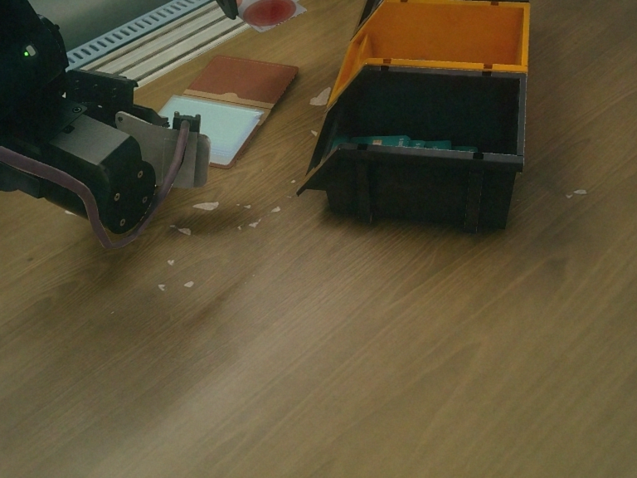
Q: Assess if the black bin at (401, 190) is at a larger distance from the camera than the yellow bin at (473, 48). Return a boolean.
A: False
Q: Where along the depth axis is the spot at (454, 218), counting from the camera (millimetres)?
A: 588 millimeters
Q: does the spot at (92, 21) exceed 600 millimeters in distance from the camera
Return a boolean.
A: True
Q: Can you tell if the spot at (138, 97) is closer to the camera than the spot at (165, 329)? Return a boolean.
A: False
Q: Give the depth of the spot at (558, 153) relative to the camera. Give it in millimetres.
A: 646 millimeters
